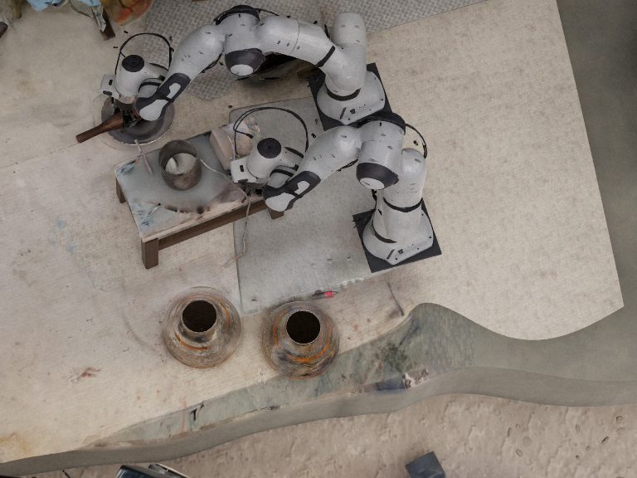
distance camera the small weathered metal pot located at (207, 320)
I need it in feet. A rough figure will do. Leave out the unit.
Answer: 14
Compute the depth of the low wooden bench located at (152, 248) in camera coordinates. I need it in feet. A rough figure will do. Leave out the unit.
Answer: 13
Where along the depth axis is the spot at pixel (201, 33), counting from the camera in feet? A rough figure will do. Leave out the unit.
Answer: 12
